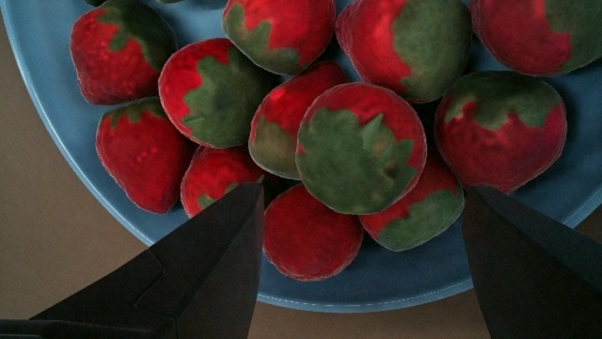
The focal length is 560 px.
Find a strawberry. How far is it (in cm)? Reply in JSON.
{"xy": [358, 122], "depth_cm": 12.3}
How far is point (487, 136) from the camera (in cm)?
13.4
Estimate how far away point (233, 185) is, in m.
0.166
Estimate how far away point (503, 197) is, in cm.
10.0
